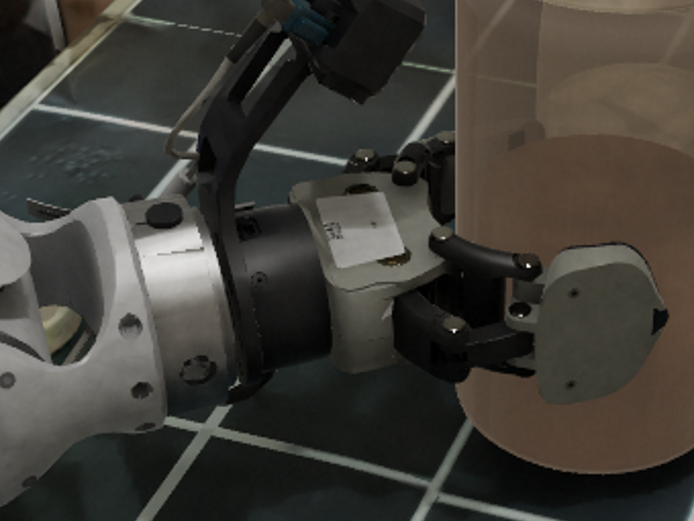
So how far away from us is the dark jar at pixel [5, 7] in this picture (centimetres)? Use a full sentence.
The dark jar at pixel [5, 7] is at a depth of 251.6 cm.

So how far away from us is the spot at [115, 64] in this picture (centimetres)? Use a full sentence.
The spot at [115, 64] is at a depth of 98.6 cm.

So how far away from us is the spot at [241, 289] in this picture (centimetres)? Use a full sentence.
The spot at [241, 289] is at a depth of 62.2 cm.

